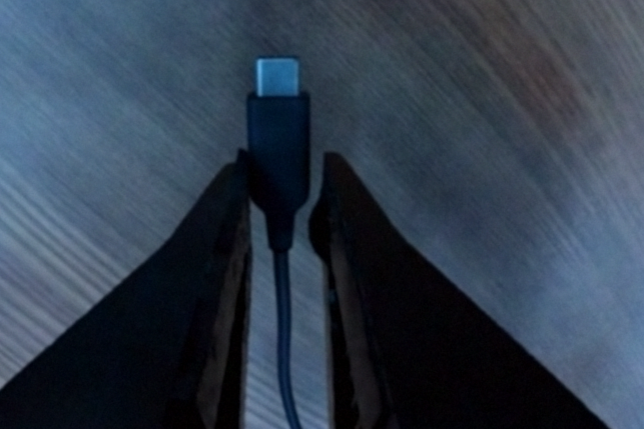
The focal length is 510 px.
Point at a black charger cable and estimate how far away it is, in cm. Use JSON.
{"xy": [285, 288], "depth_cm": 10.9}
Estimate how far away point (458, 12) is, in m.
0.124
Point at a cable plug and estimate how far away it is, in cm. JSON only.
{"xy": [279, 192], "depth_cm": 10.0}
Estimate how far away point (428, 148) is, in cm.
13.8
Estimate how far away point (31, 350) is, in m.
0.174
